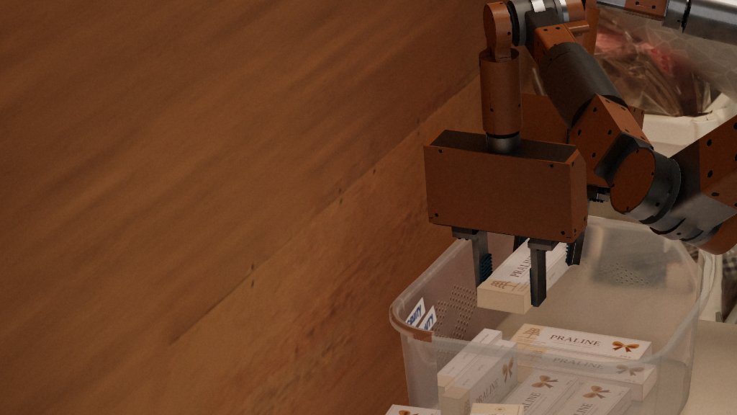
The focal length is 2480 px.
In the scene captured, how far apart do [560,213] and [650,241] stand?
0.33 metres

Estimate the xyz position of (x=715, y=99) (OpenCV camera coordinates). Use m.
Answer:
(0.396, -0.124, 2.833)

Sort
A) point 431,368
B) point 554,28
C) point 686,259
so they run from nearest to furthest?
point 554,28 < point 431,368 < point 686,259

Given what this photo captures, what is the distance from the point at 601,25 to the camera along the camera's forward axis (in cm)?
292.4

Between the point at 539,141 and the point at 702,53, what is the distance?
1.596ft

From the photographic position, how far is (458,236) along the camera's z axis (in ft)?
8.30

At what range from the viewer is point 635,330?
2808 millimetres

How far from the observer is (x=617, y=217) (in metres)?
2.91

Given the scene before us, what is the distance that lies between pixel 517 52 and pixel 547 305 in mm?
487

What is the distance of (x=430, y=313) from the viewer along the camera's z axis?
8.766 feet

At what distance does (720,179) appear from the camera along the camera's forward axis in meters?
2.12

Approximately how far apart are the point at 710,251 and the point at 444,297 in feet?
1.77

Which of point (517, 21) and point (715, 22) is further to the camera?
point (715, 22)

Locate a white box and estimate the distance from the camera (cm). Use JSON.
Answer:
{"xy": [513, 276], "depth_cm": 256.0}

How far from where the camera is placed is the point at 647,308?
279.2 cm

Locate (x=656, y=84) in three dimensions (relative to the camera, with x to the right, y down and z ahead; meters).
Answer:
(0.331, -0.141, 2.846)

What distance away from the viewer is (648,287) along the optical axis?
9.137ft

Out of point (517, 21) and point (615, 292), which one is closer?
point (517, 21)
